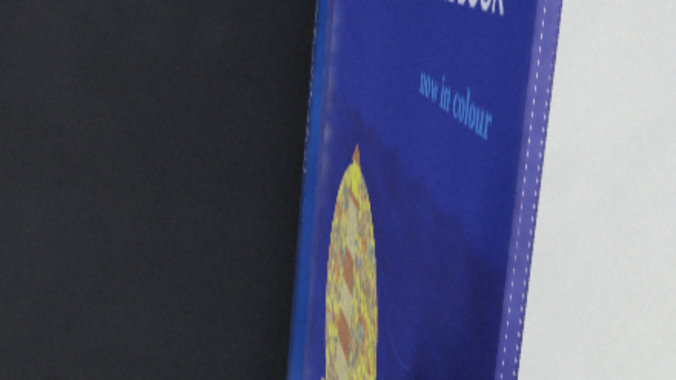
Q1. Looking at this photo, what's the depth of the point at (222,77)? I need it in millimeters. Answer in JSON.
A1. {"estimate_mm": 332}

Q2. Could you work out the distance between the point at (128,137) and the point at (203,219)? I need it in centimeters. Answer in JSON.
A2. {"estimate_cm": 3.6}

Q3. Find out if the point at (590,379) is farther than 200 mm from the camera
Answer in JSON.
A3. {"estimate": true}

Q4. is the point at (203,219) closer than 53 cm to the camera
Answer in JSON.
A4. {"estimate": true}

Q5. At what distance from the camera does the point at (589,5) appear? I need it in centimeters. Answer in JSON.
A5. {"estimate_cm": 29.8}

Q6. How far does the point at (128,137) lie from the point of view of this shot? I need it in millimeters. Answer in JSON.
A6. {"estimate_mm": 334}

